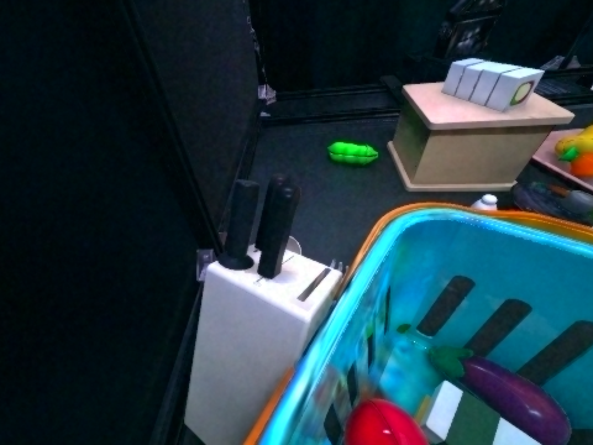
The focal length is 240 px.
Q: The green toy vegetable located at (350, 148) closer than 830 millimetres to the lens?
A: Yes
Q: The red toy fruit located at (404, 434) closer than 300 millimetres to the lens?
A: Yes
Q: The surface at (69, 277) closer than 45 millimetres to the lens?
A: No
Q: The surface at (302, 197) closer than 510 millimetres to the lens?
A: Yes
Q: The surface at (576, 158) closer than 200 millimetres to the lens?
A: No
